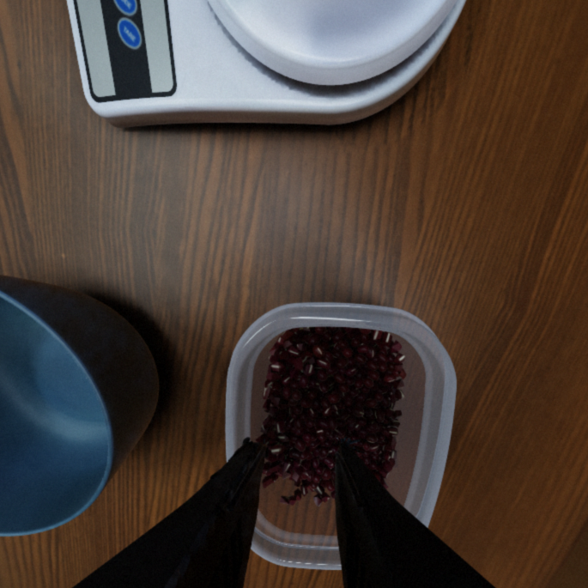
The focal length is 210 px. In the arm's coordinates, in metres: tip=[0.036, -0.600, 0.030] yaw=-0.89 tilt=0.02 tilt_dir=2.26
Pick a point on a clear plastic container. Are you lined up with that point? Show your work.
Clear plastic container: pixel (415, 435)
Going straight down, the gripper lands at: (308, 389)
Gap right in the image ≈ 0.065 m
Gap up in the image ≈ -0.020 m
Image right, in the arm's axes = (cos(yaw), sin(yaw)) = (cos(-0.89), sin(-0.89)) = (0.629, -0.777)
Image up, in the arm's axes = (-sin(yaw), cos(yaw)) = (0.777, 0.629)
Move = gap right × image right + gap up × image up = 0.065 × (0.629, -0.777) + (-0.020) × (0.777, 0.629) = (0.025, -0.063) m
Goal = tip + move = (0.036, -0.600) + (0.025, -0.063) = (0.061, -0.663) m
Distance to move = √(0.025² + (-0.063)²) = 0.068 m
Lined up (within 0.02 m)? 0.068 ≥ 0.02, so no
